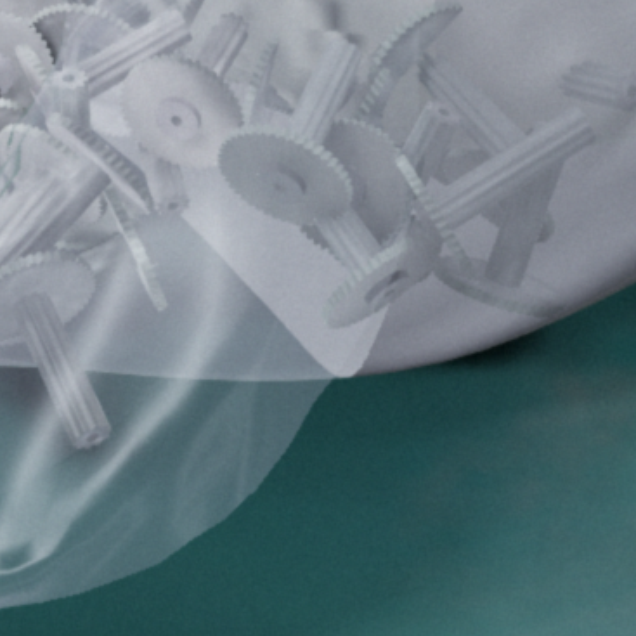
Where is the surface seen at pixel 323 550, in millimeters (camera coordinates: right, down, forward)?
(1, 32, 212)

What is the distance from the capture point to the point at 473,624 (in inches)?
8.02

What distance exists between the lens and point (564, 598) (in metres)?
0.208

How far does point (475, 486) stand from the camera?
22.2 centimetres

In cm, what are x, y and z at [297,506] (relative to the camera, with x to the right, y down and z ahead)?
(-0.3, 2.6, 21.7)

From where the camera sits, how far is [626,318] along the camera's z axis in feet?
0.821

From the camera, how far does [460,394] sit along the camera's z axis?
9.27 inches

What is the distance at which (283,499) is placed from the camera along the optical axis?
0.218 metres

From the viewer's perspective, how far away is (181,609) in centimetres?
20.3

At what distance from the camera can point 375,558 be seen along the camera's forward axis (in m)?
0.211

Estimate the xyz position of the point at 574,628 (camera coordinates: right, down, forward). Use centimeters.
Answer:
(3.4, 4.1, 20.4)

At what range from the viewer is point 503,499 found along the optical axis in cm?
22.0
